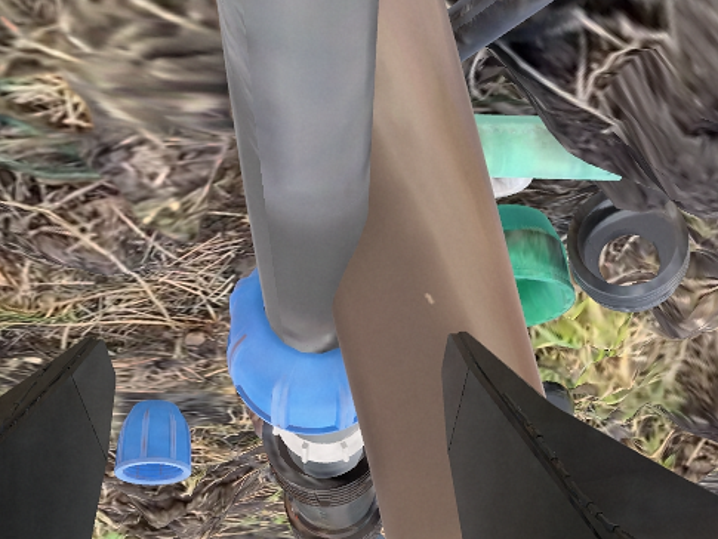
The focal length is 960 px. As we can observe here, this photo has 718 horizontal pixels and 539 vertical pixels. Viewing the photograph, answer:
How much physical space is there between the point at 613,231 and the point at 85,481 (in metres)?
0.40

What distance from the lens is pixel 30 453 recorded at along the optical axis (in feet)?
0.36

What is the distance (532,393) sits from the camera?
0.12 meters

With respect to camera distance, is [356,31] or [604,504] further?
[356,31]

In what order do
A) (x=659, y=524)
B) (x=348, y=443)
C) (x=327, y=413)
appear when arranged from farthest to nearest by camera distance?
(x=348, y=443)
(x=327, y=413)
(x=659, y=524)

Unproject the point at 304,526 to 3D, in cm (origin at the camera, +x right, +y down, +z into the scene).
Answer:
(-2.3, 10.7, 39.8)

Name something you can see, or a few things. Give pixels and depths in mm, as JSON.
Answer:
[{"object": "grey pipe", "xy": [314, 65], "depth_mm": 164}, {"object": "blue compression nut", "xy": [151, 442], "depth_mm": 666}, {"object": "white grip ring", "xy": [332, 452], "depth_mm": 315}]

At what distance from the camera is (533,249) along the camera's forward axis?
1.550 ft

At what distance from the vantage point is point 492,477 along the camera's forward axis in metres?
0.12

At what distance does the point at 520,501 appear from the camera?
0.10m

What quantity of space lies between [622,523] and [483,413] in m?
0.04

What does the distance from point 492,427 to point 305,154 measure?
0.08 m

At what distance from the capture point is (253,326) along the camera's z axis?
259mm

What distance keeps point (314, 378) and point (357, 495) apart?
10.3 centimetres

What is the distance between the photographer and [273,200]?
0.649 feet

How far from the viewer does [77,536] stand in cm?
13.0

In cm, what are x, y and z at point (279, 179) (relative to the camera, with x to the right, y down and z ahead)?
(-1.6, -1.8, 19.1)

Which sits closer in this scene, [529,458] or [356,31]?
[529,458]
